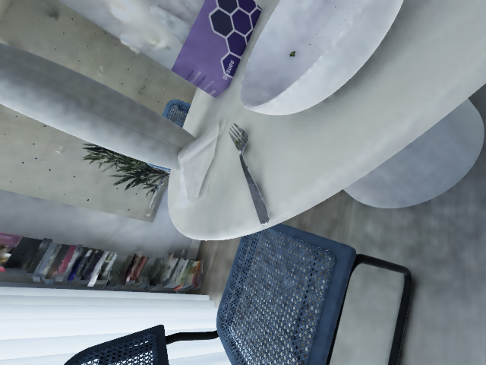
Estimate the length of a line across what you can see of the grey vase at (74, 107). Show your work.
True span ≈ 13.2 cm
Endpoints: (64, 132), (88, 76)
Apparent span = √((88 − 64)² + (132 − 76)²) = 61 px
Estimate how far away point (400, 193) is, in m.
0.728
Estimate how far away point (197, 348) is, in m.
1.073
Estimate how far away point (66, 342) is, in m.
0.874
